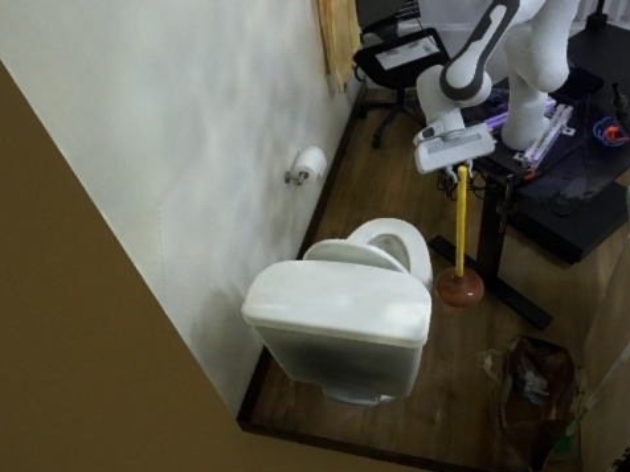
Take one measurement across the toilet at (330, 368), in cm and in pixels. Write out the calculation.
True size ≈ 40.1 cm
Endpoints: (278, 362), (415, 379)
Size in the image = √((415 - 278)² + (379 - 362)²) = 138 px
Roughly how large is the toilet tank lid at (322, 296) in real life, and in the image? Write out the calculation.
True size ≈ 48.1 cm
Endpoints: (250, 286), (431, 312)
Size in the image = √((431 - 250)² + (312 - 286)²) = 183 px
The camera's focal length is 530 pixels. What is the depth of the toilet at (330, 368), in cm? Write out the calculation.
Distance from the camera = focal length · true size / size in the image = 530 · 40.1 / 138 = 154.0 cm
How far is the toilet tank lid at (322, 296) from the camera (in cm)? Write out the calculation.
Distance from the camera = focal length · true size / size in the image = 530 · 48.1 / 183 = 139.3 cm
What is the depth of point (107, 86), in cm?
113.0
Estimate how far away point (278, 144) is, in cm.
208.9
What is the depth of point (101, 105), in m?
1.12
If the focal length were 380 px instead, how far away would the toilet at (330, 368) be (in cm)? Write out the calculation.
Distance from the camera = focal length · true size / size in the image = 380 · 40.1 / 138 = 110.4 cm
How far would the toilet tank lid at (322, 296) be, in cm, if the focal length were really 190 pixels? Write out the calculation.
Distance from the camera = focal length · true size / size in the image = 190 · 48.1 / 183 = 49.9 cm
